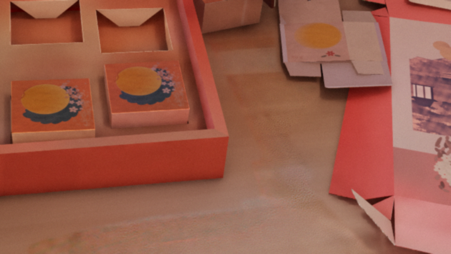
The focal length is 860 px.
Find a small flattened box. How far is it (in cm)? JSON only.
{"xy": [313, 30], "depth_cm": 112.3}
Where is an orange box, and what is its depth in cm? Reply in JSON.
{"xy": [127, 89], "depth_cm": 94.0}
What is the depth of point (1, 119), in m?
0.92
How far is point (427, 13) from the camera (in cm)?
116.2
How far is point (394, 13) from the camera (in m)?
1.16
